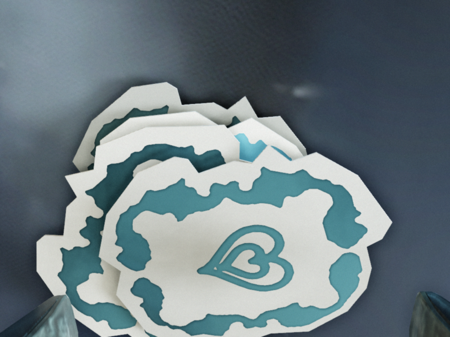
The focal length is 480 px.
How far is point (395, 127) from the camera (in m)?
0.10
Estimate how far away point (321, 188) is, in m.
0.10
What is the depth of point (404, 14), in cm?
9.2
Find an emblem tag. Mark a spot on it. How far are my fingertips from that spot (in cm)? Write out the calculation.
Where the fingertips would meet: pixel (237, 321), depth ≈ 9.8 cm
Emblem tag: pixel (249, 267), depth ≈ 11.0 cm
Ahead = object depth - fingertip depth = 11.0 - 9.8 = 1.2 cm
Right of the fingertips ≈ 0.3 cm
Down from the fingertips ≈ -0.8 cm
Total distance = √(ahead² + right² + down²) = √(1.2² + 0.3² + (-0.8)²) = 1.5 cm
